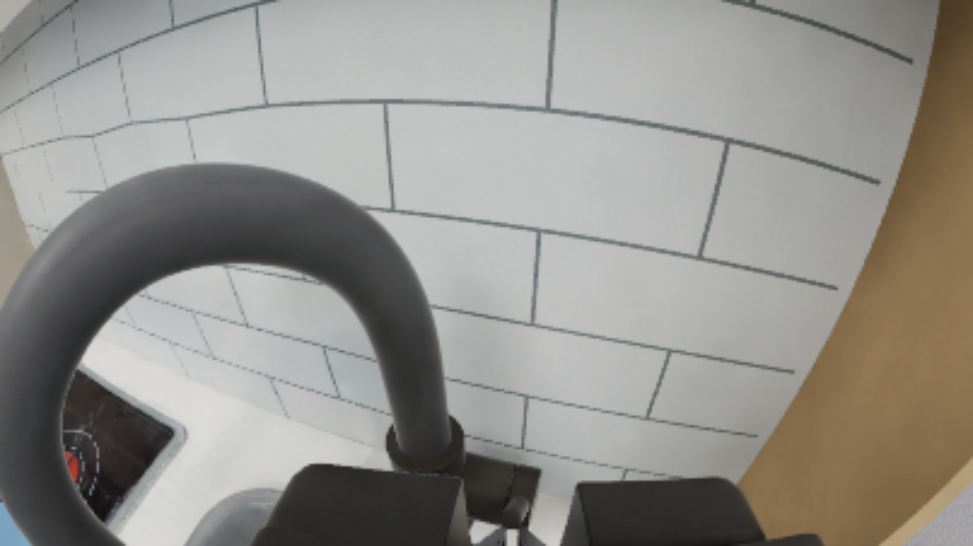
Depth aside, aligning with point (114, 68) needs a move of 18.8 centimetres to the left and 18.3 centimetres up.
The camera sees the tap lever seen at (527, 486) at a depth of 17.2 centimetres.
The gripper's remaining advance to be level with point (114, 68) is 5.8 centimetres.
The lateral shift required before the jaws line up with the tap lever seen at (527, 486) is 0.6 centimetres to the right.
Counting only the direction the gripper points, point (191, 479) is ahead of the jaw tips by 4.7 centimetres.
